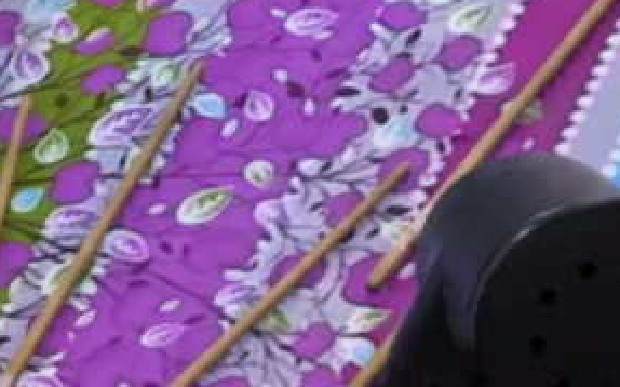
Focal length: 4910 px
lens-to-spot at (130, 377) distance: 6.5 feet.
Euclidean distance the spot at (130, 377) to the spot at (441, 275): 1.5 feet.
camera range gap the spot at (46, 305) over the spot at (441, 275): 1.5 feet.
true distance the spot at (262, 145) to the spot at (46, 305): 0.4 feet.
